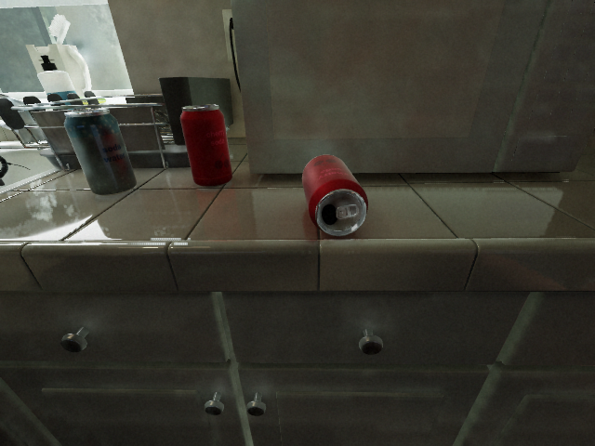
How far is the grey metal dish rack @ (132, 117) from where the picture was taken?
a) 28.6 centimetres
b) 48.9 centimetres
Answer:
b
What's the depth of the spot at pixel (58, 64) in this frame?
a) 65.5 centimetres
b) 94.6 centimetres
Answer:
b
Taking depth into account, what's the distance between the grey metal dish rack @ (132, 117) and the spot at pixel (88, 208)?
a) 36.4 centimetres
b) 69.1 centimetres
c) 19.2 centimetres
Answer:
c
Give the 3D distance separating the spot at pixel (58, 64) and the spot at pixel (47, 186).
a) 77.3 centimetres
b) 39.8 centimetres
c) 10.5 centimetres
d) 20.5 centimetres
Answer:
a
